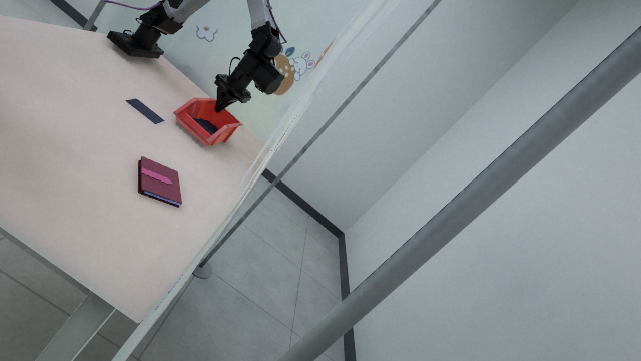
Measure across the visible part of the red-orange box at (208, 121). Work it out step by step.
Real size ≈ 17.2 cm
Endpoints: (187, 102), (228, 139)
Size in pixels = sqrt((228 - 187)^2 + (139 - 102)^2) = 55 px
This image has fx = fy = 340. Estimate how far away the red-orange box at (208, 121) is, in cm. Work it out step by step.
Distance from the camera = focal length * real size / size in pixels = 340 * 17.2 / 55 = 106.3 cm
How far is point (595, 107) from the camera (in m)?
0.207
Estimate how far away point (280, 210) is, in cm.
293.5
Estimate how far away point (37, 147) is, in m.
0.514
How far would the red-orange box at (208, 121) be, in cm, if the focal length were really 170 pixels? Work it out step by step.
Distance from the camera = focal length * real size / size in pixels = 170 * 17.2 / 55 = 53.2 cm
